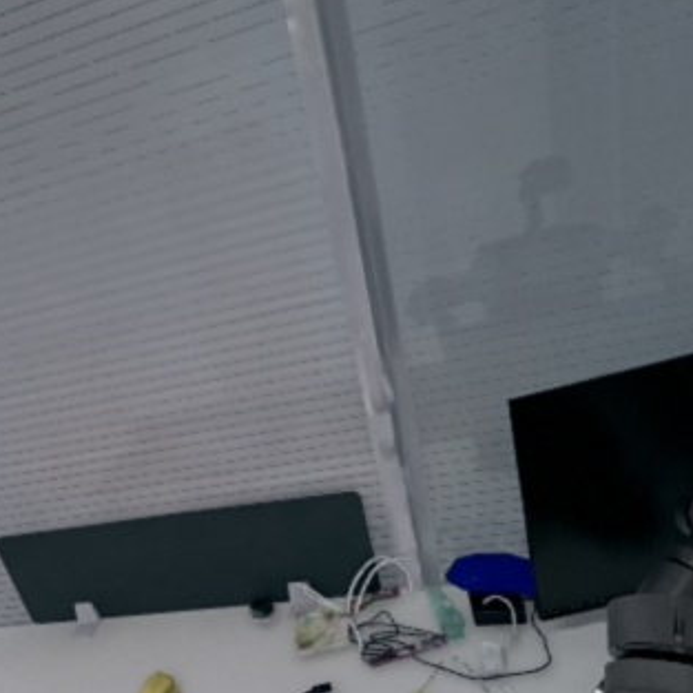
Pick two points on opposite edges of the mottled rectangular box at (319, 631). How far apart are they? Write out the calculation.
True size ≈ 10.2 cm
Edges: (294, 633), (349, 630)
Size in the image = √((349 - 294)² + (633 - 630)²) = 55 px
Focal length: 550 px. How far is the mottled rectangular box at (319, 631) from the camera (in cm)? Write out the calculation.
Depth = focal length × true size / size in the image = 550 × 10.2 / 55 = 102.0 cm
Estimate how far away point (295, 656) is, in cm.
102.2
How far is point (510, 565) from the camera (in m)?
0.991
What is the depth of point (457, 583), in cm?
100.1
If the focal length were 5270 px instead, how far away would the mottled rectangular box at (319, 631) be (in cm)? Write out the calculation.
Depth = focal length × true size / size in the image = 5270 × 10.2 / 55 = 977.3 cm
